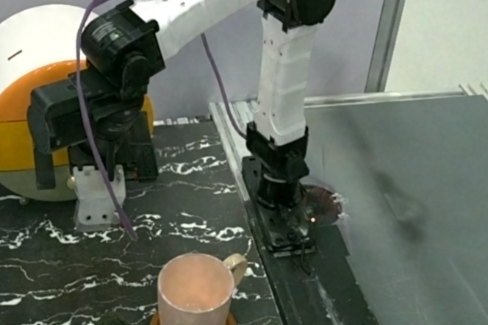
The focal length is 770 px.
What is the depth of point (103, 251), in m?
1.081
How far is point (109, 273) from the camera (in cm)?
104.8
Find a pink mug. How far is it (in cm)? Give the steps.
Location: (202, 284)
Endpoints: (158, 282), (228, 310)
Apparent size = sqrt((228 - 158)^2 + (310 - 282)^2) = 75 px
True size ≈ 9.1 cm
Distance = focal length * true size / apparent size = 770 * 9.1 / 75 = 93.4 cm
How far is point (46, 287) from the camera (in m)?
1.016
